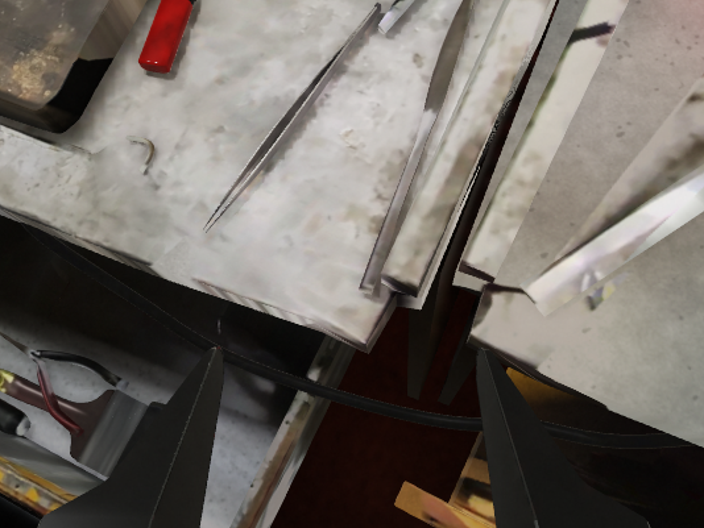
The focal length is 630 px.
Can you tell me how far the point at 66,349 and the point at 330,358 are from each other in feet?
0.878

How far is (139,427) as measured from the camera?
548 millimetres

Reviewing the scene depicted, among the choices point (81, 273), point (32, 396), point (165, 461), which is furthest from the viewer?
point (81, 273)

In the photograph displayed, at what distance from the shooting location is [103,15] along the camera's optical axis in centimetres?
38.9

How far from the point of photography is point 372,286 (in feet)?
1.124

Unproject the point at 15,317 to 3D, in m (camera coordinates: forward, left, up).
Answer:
(0.598, 0.319, -0.051)

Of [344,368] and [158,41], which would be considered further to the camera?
[344,368]

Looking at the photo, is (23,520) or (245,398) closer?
(245,398)

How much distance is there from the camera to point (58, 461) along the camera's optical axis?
21.24 inches

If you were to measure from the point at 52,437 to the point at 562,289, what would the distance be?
464 millimetres

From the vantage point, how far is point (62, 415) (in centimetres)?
55.3

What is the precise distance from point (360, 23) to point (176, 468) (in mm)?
365

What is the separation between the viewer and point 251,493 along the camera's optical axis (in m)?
0.457

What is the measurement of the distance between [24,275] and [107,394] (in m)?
0.151

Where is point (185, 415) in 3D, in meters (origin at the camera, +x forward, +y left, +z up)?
(0.082, 0.022, -0.020)

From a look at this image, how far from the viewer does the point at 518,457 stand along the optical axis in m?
0.074

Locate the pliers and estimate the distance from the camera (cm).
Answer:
(41,354), 57.2 cm

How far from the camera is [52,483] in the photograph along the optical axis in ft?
1.591

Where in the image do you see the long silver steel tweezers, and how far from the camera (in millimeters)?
[299,104], 385 millimeters
